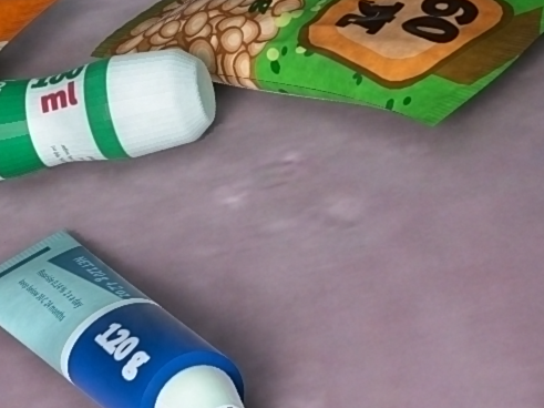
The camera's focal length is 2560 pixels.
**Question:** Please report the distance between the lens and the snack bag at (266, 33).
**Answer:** around 99.8 centimetres

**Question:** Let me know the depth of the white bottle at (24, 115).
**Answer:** around 98.2 centimetres

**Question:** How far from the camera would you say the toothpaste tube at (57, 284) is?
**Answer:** around 89.4 centimetres

